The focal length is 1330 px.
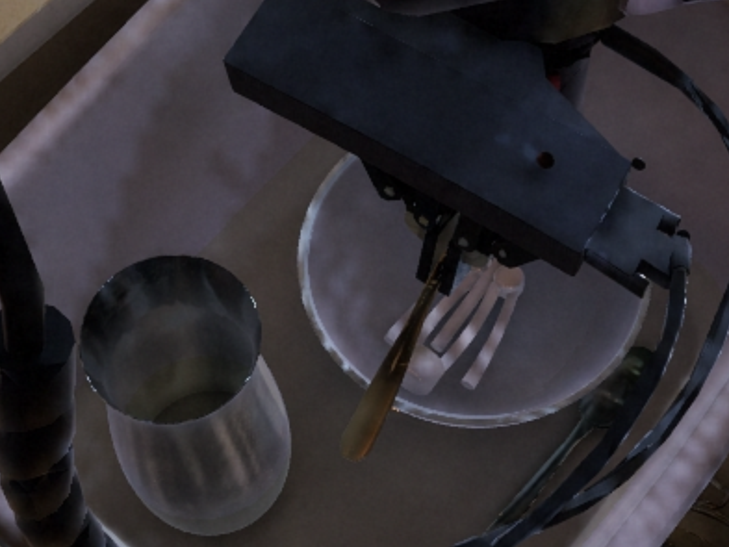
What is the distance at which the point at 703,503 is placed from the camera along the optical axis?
69.0cm

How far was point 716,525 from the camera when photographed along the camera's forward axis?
0.72 metres

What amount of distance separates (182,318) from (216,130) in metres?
0.10

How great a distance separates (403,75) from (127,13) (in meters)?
0.23

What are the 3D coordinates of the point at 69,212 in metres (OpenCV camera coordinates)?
(-0.134, -0.028, 0.605)

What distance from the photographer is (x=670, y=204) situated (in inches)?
27.28

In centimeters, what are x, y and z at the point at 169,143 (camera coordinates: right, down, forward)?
(-9.4, -6.2, 64.3)

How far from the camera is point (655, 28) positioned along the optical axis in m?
0.62

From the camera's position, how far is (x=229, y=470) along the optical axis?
0.60 meters

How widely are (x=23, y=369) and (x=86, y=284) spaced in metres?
0.49

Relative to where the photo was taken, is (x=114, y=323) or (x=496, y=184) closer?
(x=496, y=184)

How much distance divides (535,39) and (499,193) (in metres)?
0.07

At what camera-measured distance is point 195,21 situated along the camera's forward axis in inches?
24.38

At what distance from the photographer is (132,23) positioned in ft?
1.96

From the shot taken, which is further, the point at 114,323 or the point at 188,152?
the point at 188,152

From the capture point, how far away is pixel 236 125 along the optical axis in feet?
2.23
